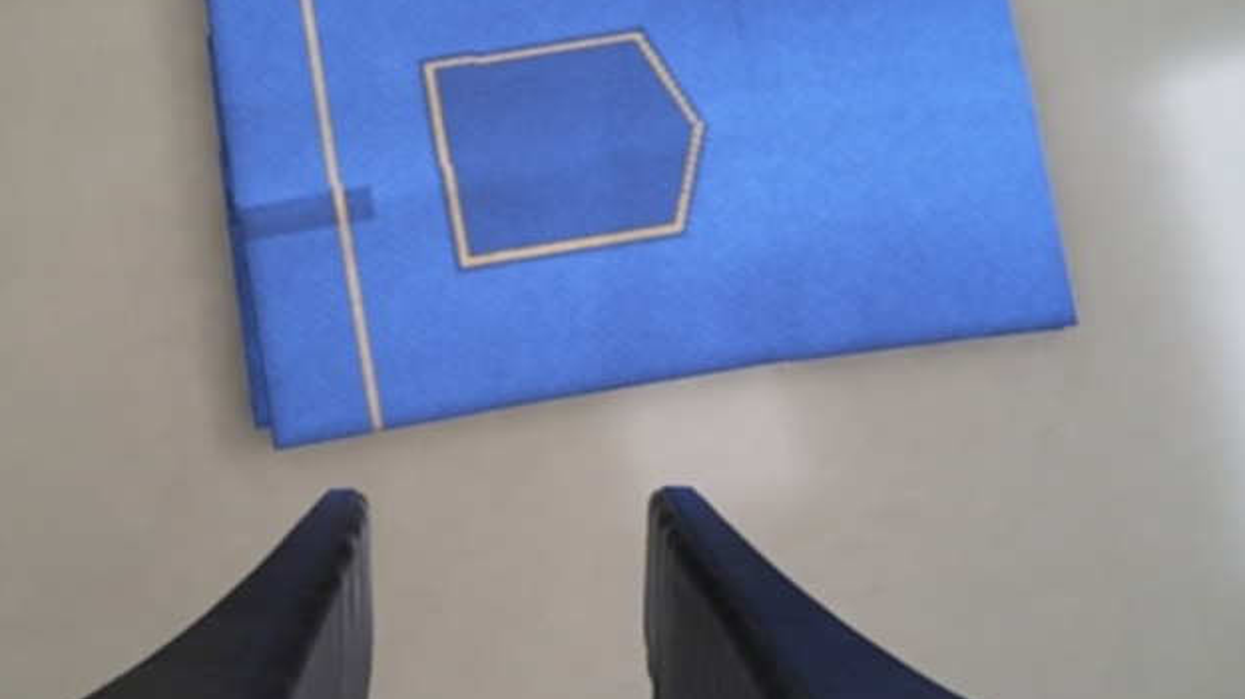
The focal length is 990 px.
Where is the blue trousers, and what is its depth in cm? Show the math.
Pixel: (720, 168)
Edges: (223, 196), (1025, 72)
Apparent size = sqrt((1025 - 223)^2 + (196 - 72)^2) = 812 px
Actual size ≈ 24.5 cm
Distance from the camera = focal length * actual size / apparent size = 990 * 24.5 / 812 = 29.9 cm
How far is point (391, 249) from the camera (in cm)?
29.0
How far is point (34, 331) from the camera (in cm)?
30.3
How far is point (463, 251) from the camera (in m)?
0.291
